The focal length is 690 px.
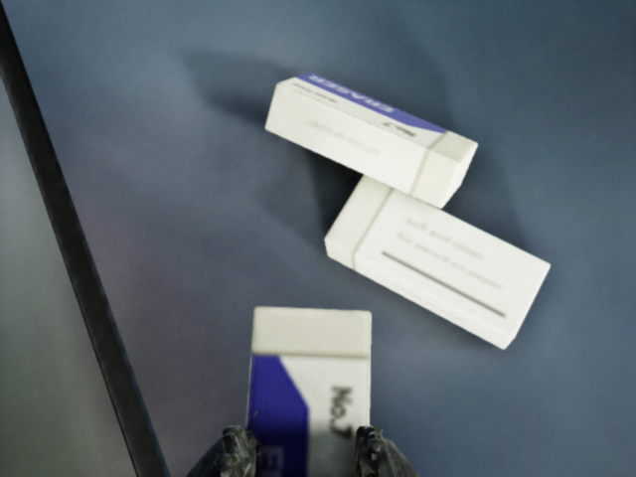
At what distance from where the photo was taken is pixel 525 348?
14.1 centimetres

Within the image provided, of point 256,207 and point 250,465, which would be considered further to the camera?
point 256,207

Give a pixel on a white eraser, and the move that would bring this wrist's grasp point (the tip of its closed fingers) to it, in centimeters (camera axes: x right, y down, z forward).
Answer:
[405, 147], offset (1.9, -5.0, 4.1)

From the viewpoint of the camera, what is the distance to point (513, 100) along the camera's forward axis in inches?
6.31

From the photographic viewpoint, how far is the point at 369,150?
141 millimetres

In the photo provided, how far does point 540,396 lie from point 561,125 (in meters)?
0.061

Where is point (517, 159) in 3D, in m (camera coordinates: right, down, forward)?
(0.045, -0.018, 0.155)

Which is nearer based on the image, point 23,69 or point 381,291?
point 381,291

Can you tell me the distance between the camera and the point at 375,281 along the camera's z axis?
14.8 centimetres

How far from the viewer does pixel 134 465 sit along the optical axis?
0.142m

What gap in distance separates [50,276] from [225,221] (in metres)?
0.041

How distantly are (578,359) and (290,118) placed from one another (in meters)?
0.076

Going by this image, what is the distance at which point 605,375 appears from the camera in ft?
0.451

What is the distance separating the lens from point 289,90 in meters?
0.143

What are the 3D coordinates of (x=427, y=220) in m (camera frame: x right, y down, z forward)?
(0.022, -0.004, 0.140)

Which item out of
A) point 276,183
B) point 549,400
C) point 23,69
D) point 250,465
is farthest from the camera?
point 23,69

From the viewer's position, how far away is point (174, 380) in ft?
0.472

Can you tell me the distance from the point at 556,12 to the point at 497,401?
0.311ft
